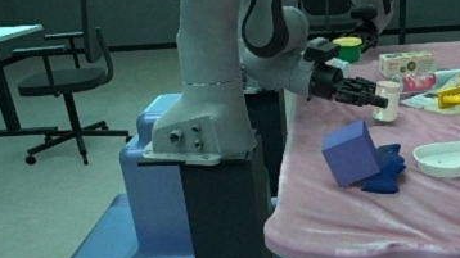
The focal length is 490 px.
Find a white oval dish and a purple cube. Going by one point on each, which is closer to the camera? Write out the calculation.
White oval dish: pixel (442, 154), depth ≈ 87.3 cm
Purple cube: pixel (350, 150), depth ≈ 75.6 cm
Comparison: 75.6 < 87.3
Answer: purple cube
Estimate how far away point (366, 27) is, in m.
1.72
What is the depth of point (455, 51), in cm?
172.4
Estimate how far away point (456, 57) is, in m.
1.64
